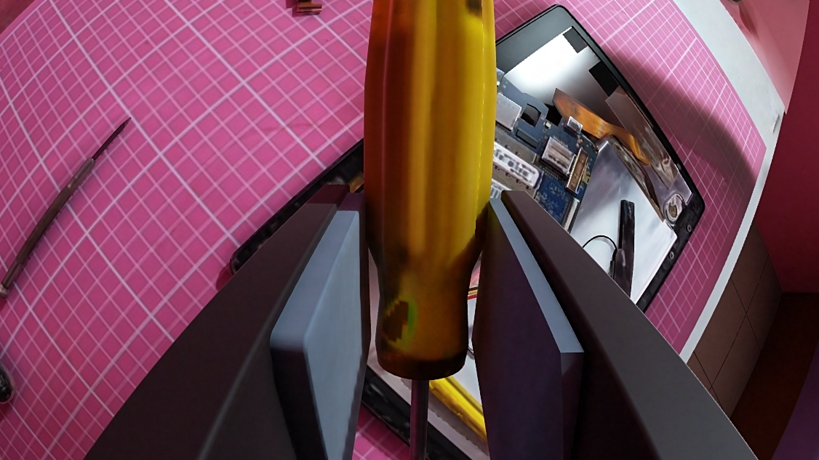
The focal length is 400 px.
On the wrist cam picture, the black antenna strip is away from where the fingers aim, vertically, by 6.1 centimeters down.
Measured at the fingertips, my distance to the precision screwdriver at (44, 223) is 18.0 centimeters.
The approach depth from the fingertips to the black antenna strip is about 11.2 centimeters.
